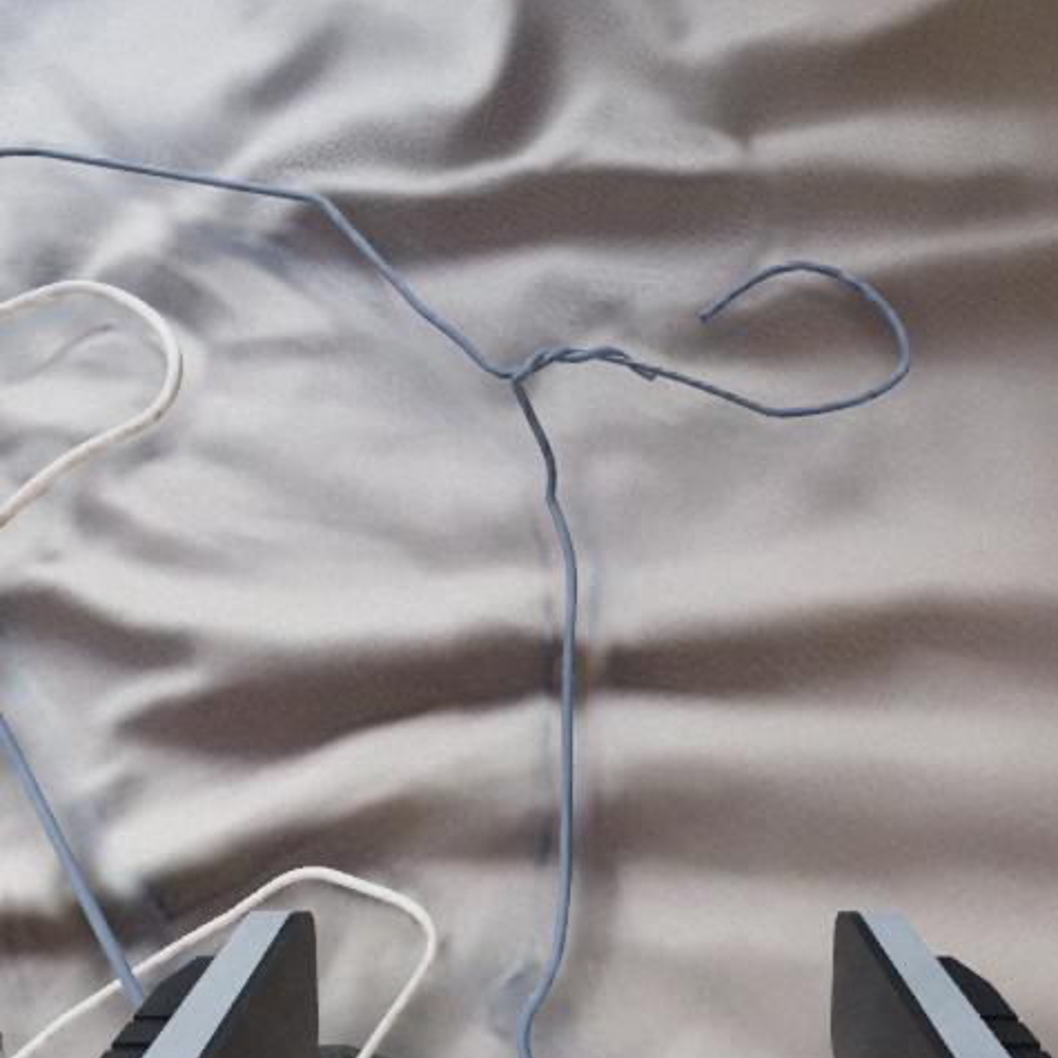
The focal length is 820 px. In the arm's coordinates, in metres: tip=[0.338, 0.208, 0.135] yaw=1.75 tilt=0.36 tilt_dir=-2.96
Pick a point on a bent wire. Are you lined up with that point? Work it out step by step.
Bent wire: at (883, 306)
Going straight down, the gripper lands at: (573, 884)
Offset right in the picture ≈ 0.080 m
Offset up in the picture ≈ 0.140 m
Picture right, in the arm's axes = (cos(yaw), sin(yaw)) = (cos(1.75), sin(1.75)) = (-0.178, 0.984)
Picture up, in the arm's axes = (-sin(yaw), cos(yaw)) = (-0.984, -0.178)
Move = offset right × picture right + offset up × picture up = 0.080 × (-0.178, 0.984) + 0.140 × (-0.984, -0.178) = (-0.152, 0.054) m
New position = tip + move = (0.338, 0.208) + (-0.152, 0.054) = (0.186, 0.262) m
Distance to move = √((-0.152)² + 0.054²) = 0.161 m
Lined up (within 0.02 m)? 0.161 ≥ 0.02, so no
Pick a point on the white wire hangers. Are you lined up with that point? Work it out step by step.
White wire hangers: at (25, 304)
Going straight down, the gripper lands at: (573, 884)
Offset right in the picture ≈ -0.136 m
Offset up in the picture ≈ 0.137 m
Picture right, in the arm's axes = (cos(yaw), sin(yaw)) = (cos(1.75), sin(1.75)) = (-0.178, 0.984)
Picture up, in the arm's axes = (-sin(yaw), cos(yaw)) = (-0.984, -0.178)
Move = offset right × picture right + offset up × picture up = -0.136 × (-0.178, 0.984) + 0.137 × (-0.984, -0.178) = (-0.111, -0.158) m
New position = tip + move = (0.338, 0.208) + (-0.111, -0.158) = (0.227, 0.050) m
Distance to move = √((-0.111)² + (-0.158)²) = 0.193 m
Lined up (within 0.02 m)? 0.193 ≥ 0.02, so no
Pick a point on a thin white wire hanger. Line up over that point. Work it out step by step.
Thin white wire hanger: at (255, 898)
Going straight down, the gripper lands at: (573, 884)
Offset right in the picture ≈ -0.065 m
Offset up in the picture ≈ 0.001 m
Picture right, in the arm's axes = (cos(yaw), sin(yaw)) = (cos(1.75), sin(1.75)) = (-0.178, 0.984)
Picture up, in the arm's axes = (-sin(yaw), cos(yaw)) = (-0.984, -0.178)
Move = offset right × picture right + offset up × picture up = -0.065 × (-0.178, 0.984) + 0.001 × (-0.984, -0.178) = (0.011, -0.064) m
New position = tip + move = (0.338, 0.208) + (0.011, -0.064) = (0.349, 0.144) m
Distance to move = √(0.011² + (-0.064)²) = 0.065 m
Lined up already (within 0.02 m)? 0.065 ≥ 0.02, so no
